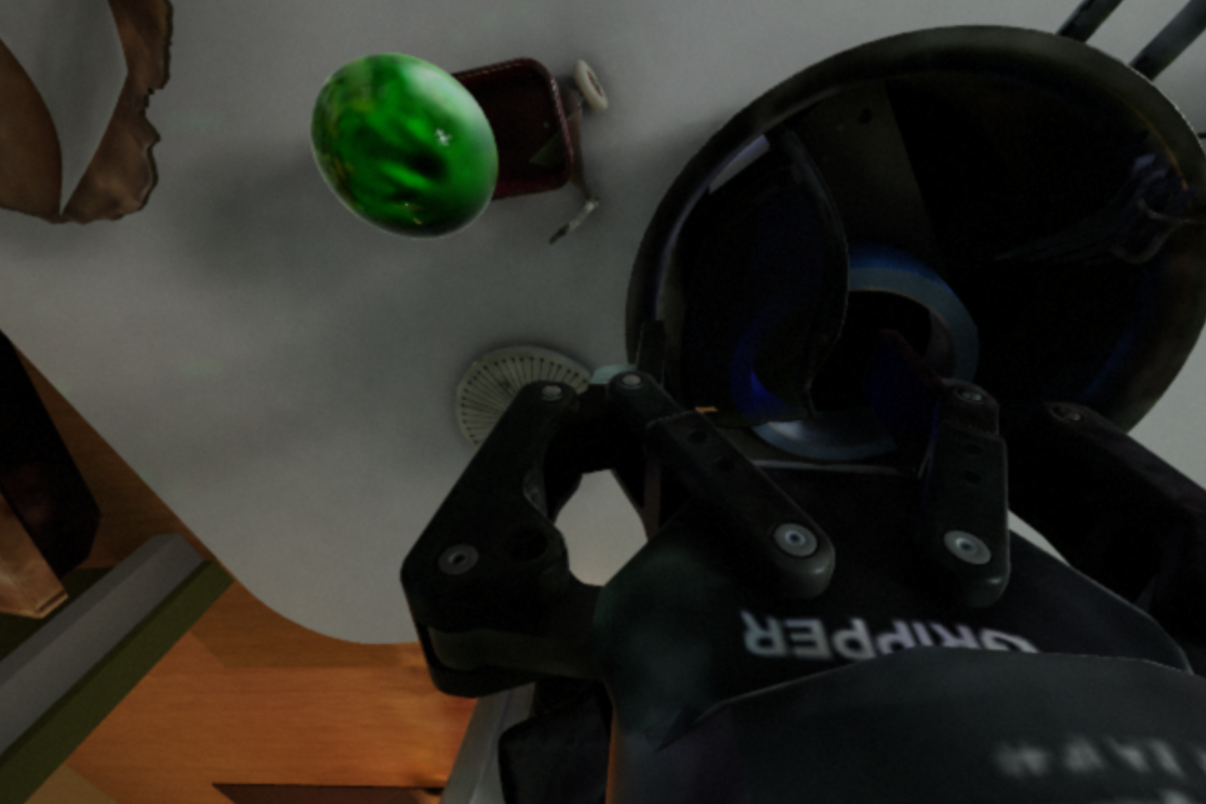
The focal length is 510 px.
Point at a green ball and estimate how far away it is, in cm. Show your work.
Pixel: (428, 153)
Edges: (344, 205), (463, 86)
Span in pixels = sqrt((463 - 344)**2 + (205 - 86)**2) = 168 px
True span ~ 6.0 cm
Depth = focal length * true span / span in pixels = 510 * 6.0 / 168 = 18.2 cm
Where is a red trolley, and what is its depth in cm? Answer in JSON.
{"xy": [533, 140], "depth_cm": 22.3}
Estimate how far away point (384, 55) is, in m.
0.172
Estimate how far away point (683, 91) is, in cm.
23.0
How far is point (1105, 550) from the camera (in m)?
0.102
